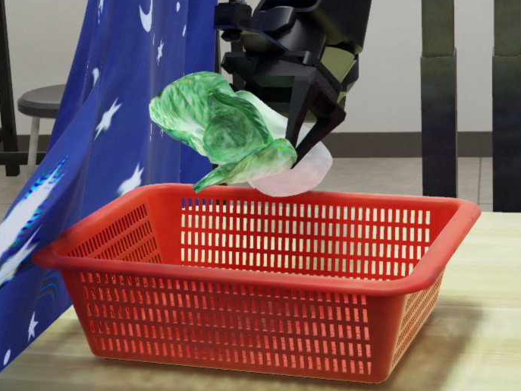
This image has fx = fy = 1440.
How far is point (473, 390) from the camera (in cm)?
118.9
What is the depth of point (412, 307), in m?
1.228
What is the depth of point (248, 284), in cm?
117.0
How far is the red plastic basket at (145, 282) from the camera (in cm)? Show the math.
Real size ≈ 33.5 cm
Opposite edges: (60, 272), (439, 292)
Size in the image = √((439 − 60)² + (292 − 272)²) = 380 px
Distance = focal length × real size ÷ size in the image = 1440 × 33.5 ÷ 380 = 126.9 cm
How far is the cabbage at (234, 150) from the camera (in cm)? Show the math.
Real size ≈ 16.4 cm
Opposite edges: (155, 95), (296, 194)
Size in the image = √((296 − 155)² + (194 − 95)²) = 172 px
Distance = focal length × real size ÷ size in the image = 1440 × 16.4 ÷ 172 = 137.3 cm
